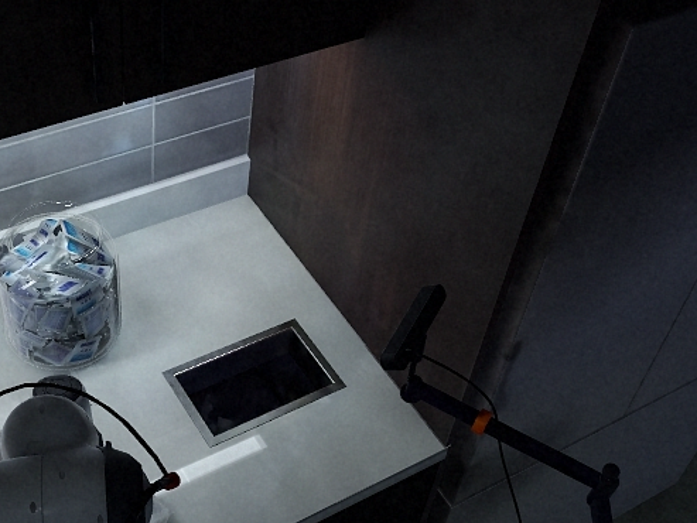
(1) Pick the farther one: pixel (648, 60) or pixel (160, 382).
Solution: pixel (160, 382)
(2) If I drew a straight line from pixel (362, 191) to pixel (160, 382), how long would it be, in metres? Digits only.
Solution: 0.5
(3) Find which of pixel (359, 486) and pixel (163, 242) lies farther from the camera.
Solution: pixel (163, 242)
